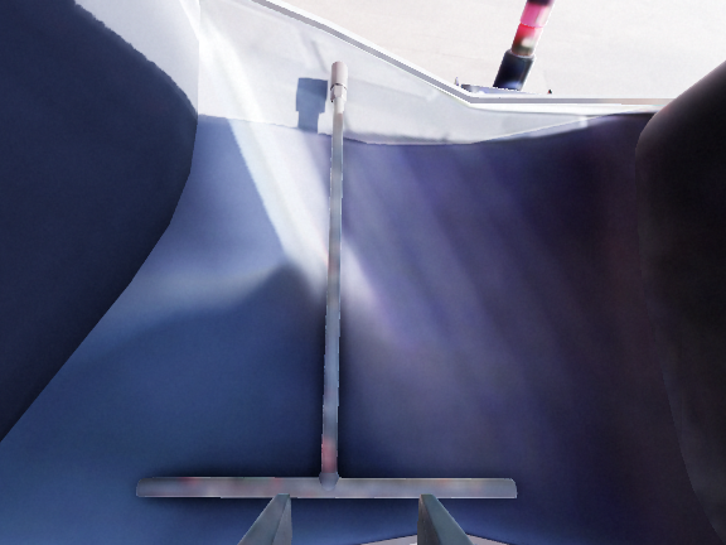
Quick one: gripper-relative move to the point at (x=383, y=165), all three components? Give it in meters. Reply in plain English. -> The move is 0.024 meters right, 0.086 meters up and 0.214 meters forward.
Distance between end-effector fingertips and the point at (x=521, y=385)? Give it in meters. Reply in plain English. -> 0.170 meters.
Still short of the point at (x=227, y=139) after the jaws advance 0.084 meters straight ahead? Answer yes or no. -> yes
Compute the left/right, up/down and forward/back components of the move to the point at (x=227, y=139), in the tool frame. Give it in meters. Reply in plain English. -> The TCP reaches the point at (x=227, y=139) after a tool-frame translation of 0.085 meters left, 0.103 meters up and 0.194 meters forward.
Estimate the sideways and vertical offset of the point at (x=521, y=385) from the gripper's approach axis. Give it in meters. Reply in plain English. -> To center the point at (x=521, y=385) on the tool axis, the gripper moves 0.103 meters right and 0.045 meters down.
